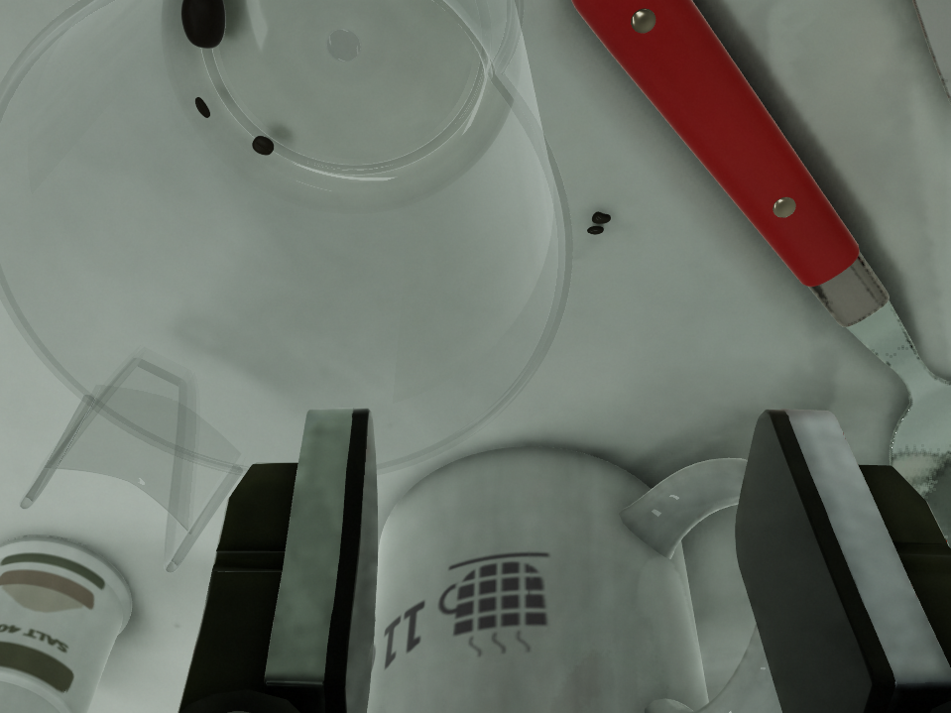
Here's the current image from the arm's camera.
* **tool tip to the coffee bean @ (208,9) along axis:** 4.8 inches
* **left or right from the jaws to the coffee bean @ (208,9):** Left
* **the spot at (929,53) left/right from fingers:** Right: 3.2 inches
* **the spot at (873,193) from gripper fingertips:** 5.9 inches
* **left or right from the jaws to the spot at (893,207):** Right
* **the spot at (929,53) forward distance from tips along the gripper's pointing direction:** 4.9 inches
